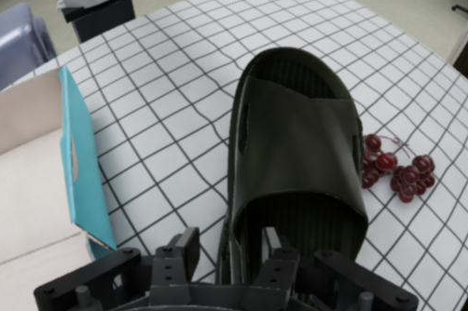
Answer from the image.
pixel (190, 141) left or right of hand:
Left
pixel (190, 141) distance along gripper axis:
6.9 inches
